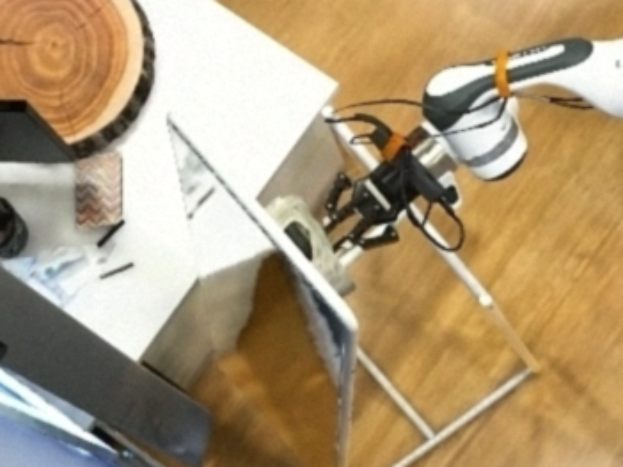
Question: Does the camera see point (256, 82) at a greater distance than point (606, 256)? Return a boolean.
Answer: false

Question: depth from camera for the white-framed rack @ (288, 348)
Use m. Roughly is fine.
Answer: 3.2 m

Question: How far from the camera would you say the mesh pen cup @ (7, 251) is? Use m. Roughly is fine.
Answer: 3.5 m

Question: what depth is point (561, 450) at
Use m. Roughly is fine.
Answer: 4.1 m

